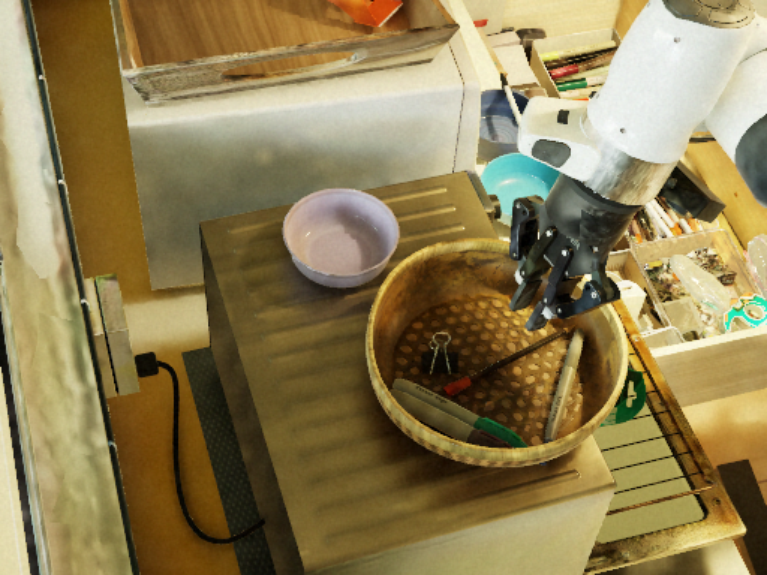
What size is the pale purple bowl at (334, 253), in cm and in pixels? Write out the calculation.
Physical span ≈ 11.7 cm
Edge pixels: (283, 238), (399, 238)
Span in the image = 399 - 283 = 116 px
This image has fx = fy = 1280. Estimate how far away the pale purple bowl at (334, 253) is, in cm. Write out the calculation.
Depth = focal length × physical span / span in the image = 1280 × 11.7 / 116 = 129.1 cm
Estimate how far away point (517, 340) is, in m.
1.25
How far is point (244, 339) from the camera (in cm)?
124.6
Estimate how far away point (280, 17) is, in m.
1.46
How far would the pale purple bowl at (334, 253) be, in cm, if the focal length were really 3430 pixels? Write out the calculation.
Depth = focal length × physical span / span in the image = 3430 × 11.7 / 116 = 346.0 cm
